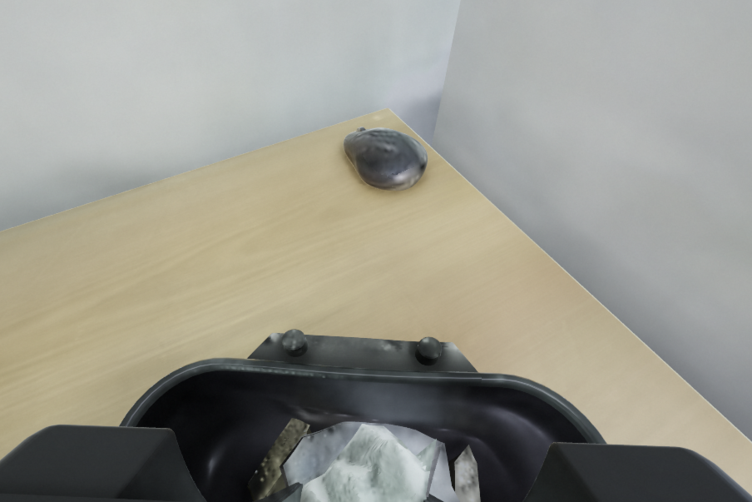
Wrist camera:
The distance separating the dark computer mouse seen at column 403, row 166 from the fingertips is 36.7 centimetres.
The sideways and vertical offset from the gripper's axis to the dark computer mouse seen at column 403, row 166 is 5.1 centimetres to the right and 11.6 centimetres up.
